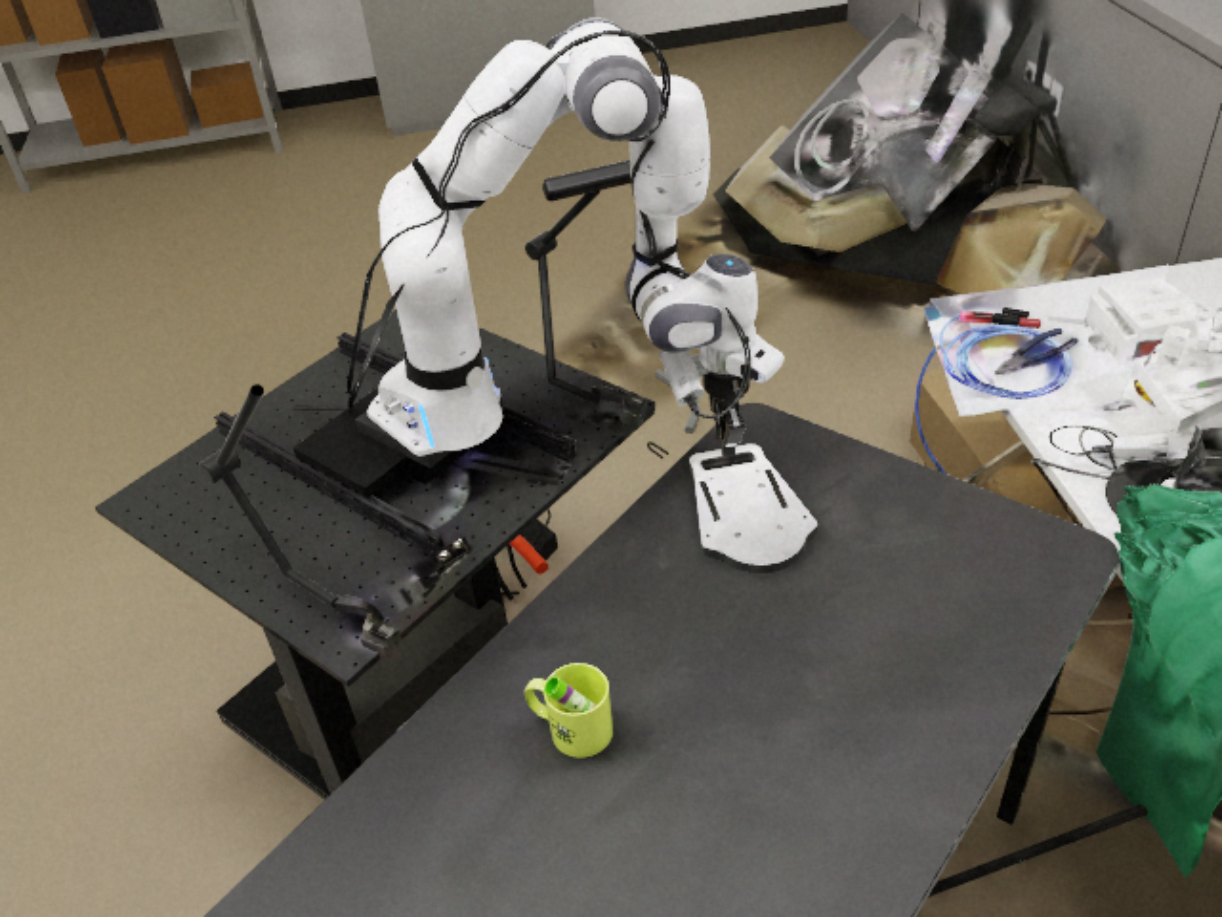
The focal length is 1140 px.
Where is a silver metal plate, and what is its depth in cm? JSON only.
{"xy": [751, 507], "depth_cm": 183.6}
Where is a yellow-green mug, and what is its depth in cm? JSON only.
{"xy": [585, 726], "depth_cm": 147.5}
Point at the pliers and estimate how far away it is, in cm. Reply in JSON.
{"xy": [1016, 356], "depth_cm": 212.5}
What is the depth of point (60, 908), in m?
2.176
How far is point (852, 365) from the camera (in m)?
3.294
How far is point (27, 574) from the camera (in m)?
2.882
